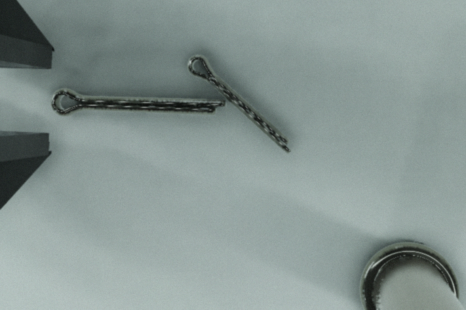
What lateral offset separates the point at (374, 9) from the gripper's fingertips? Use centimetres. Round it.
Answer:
right 10 cm
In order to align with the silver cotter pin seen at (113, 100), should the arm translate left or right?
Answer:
right
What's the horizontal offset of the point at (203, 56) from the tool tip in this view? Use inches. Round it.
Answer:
right 2 in
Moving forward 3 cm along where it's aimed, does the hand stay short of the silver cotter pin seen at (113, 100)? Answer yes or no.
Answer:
no
